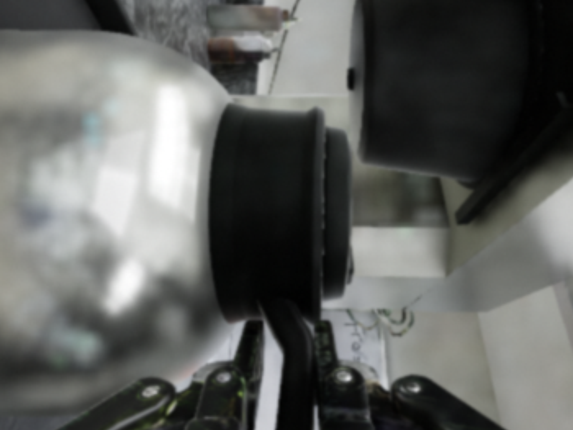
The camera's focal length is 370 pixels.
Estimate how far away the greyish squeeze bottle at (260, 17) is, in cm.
80.6
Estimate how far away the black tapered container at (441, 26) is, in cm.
21.5
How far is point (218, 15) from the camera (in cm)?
80.0
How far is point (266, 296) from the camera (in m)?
0.138
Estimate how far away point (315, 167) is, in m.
0.128
